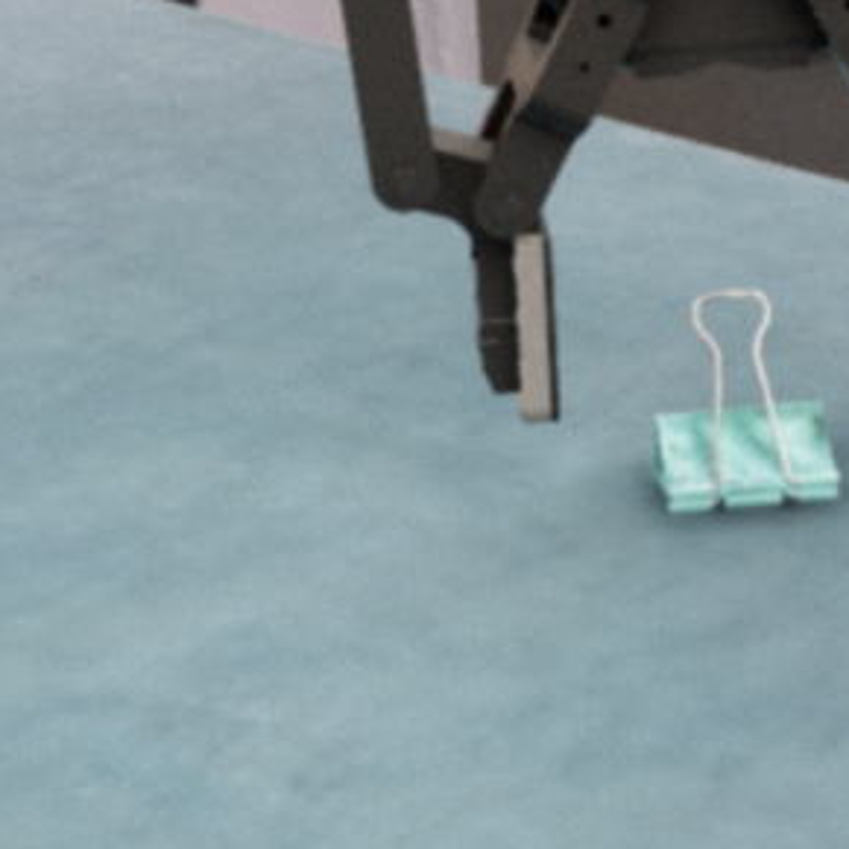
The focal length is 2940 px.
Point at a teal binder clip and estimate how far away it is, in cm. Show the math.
Position in the image: (692, 446)
Opposite edges: (729, 290), (750, 505)
Size in pixels = √((750 − 729)² + (505 − 290)²) = 216 px
Actual size ≈ 4.2 cm
Depth = focal length × actual size / size in pixels = 2940 × 4.2 / 216 = 57.2 cm
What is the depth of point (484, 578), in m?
0.531
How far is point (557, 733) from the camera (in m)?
0.476
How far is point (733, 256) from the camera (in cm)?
68.1
